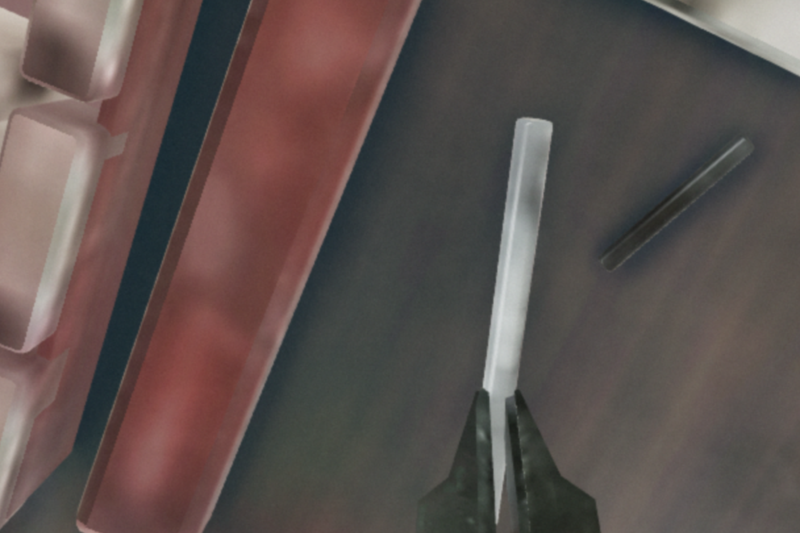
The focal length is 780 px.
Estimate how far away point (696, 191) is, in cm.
17.3
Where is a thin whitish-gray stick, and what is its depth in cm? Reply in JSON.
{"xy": [524, 223], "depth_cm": 14.0}
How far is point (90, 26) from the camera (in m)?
0.13
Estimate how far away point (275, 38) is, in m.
0.14
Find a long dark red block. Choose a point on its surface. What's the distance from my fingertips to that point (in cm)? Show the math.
Where the fingertips would meet: at (495, 386), depth ≈ 16.0 cm
Long dark red block: at (155, 486), depth ≈ 17.7 cm
Ahead = object depth − fingertip depth = 17.7 − 16.0 = 1.7 cm
Right of the fingertips ≈ -7.7 cm
Down from the fingertips ≈ 2.5 cm
Distance = √(ahead² + right² + down²) = √(1.7² + (-7.7)² + 2.5²) = 8.3 cm
